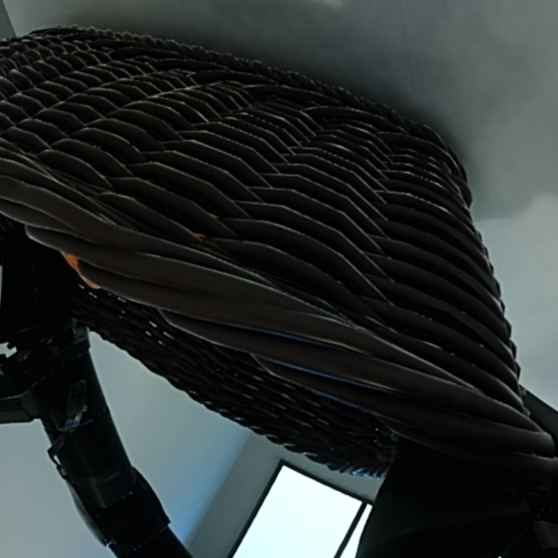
Of the surface at 44,146 and the surface at 245,102, which has the smaller depth? -> The surface at 44,146
How far back from the lens is the dark brown woven basket at 387,315? -> 2.2 in
Camera-wise, the surface at 196,416 or the surface at 354,210, which is closer? -> The surface at 354,210
Straight-line distance, the dark brown woven basket at 387,315 to the surface at 215,416? -> 59.3 in
Farther one, the surface at 536,93 or the surface at 215,416? -> The surface at 215,416
How far off is the surface at 505,101 from whoever took this picture? -> 3.5 in
Kindly provide the distance between the surface at 44,146 and the surface at 245,102. -> 2.3 in
